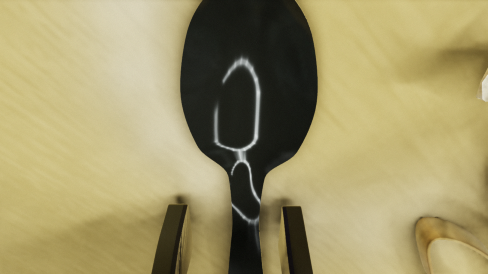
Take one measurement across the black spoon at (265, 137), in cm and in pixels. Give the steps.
Actual span ≈ 3.3 cm
Opposite edges: (192, 137), (305, 137)
Span in pixels = 305 − 192 = 113 px
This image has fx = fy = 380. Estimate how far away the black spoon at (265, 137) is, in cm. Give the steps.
Depth = focal length × actual span / span in pixels = 380 × 3.3 / 113 = 11.1 cm
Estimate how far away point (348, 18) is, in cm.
10.1
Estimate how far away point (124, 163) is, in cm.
12.9
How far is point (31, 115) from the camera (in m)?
0.120
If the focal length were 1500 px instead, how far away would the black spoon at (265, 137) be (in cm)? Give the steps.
Depth = focal length × actual span / span in pixels = 1500 × 3.3 / 113 = 43.8 cm
